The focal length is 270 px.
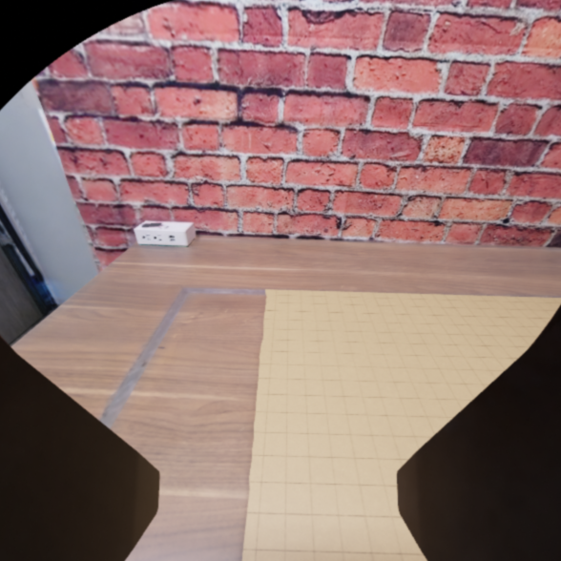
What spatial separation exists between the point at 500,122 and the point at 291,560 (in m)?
0.88

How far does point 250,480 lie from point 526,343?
0.49m

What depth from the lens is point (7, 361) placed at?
0.04m

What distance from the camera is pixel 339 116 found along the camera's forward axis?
2.051ft

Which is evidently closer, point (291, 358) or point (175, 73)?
point (291, 358)

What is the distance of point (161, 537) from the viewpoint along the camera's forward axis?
9.36 inches

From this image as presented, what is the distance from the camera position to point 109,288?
1.858ft

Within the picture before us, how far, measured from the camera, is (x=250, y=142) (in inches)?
26.40

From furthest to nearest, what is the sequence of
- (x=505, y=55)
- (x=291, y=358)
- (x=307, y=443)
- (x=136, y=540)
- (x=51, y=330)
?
(x=505, y=55) > (x=51, y=330) > (x=291, y=358) > (x=307, y=443) > (x=136, y=540)

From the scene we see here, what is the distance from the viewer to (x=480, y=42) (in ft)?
1.80

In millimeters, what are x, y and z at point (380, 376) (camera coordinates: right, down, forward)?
(146, 140, 382)

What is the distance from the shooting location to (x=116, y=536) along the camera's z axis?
0.205 feet

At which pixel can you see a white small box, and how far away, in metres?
[180,233], 0.714 metres

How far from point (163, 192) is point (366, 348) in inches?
26.16

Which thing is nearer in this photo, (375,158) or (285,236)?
(375,158)

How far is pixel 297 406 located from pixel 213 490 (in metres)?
0.13

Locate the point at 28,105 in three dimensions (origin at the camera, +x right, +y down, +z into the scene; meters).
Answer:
(-1.160, -0.804, 1.271)

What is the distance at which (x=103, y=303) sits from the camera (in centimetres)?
52.3
